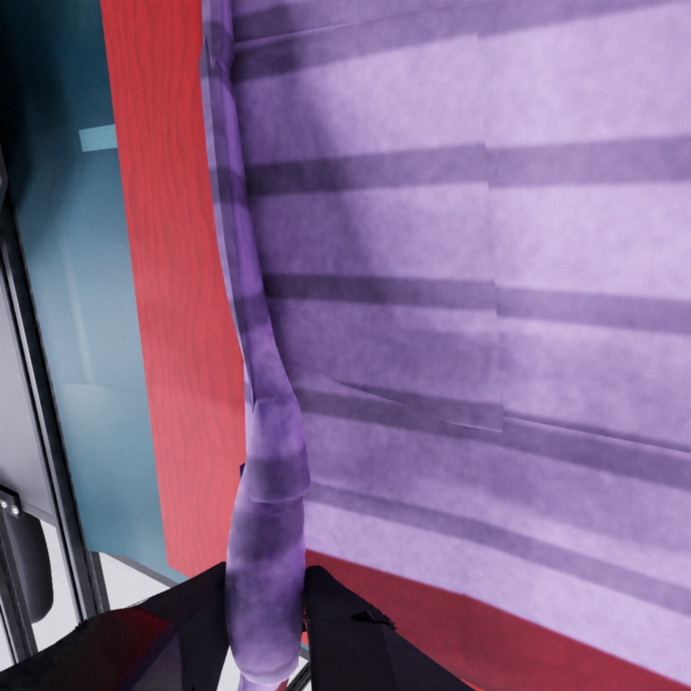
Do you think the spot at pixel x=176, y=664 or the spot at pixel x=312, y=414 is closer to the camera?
The spot at pixel x=176, y=664 sits closer.
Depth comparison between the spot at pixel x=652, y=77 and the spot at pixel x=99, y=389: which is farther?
That would be the spot at pixel x=99, y=389.
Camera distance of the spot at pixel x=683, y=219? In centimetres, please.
The camera is 8.6 cm from the spot at pixel x=683, y=219.
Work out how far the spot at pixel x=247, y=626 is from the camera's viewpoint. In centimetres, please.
The depth is 8.6 cm.
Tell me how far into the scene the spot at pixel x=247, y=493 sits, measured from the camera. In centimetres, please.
9.3 cm from the camera.
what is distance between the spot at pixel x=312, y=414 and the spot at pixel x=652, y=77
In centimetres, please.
About 9.7 cm apart.
